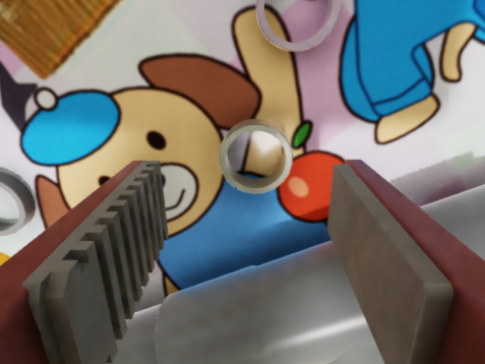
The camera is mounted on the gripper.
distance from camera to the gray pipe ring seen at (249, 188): 10 centimeters
